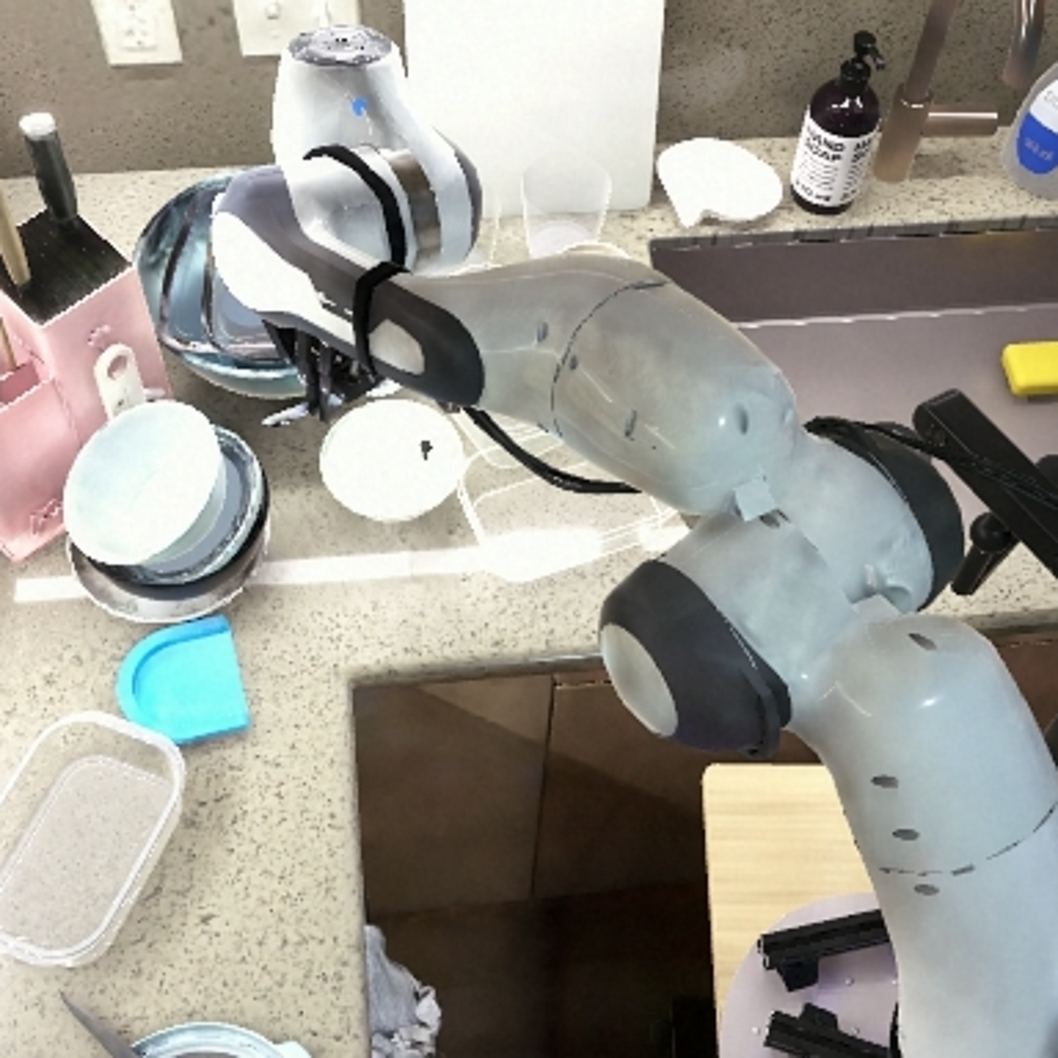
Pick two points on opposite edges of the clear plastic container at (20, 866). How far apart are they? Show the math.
True span ≈ 19.5 cm
Opposite edges: (8, 952), (134, 724)
Span in the image = √((134 − 8)² + (952 − 724)²) = 260 px
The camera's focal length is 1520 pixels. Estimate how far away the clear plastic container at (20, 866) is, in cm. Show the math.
Depth = focal length × true span / span in the image = 1520 × 19.5 / 260 = 114.0 cm
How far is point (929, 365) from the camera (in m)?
1.74
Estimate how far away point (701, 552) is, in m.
0.79
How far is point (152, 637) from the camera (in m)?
1.31
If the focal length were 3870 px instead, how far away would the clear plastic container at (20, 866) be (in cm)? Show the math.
Depth = focal length × true span / span in the image = 3870 × 19.5 / 260 = 290.2 cm
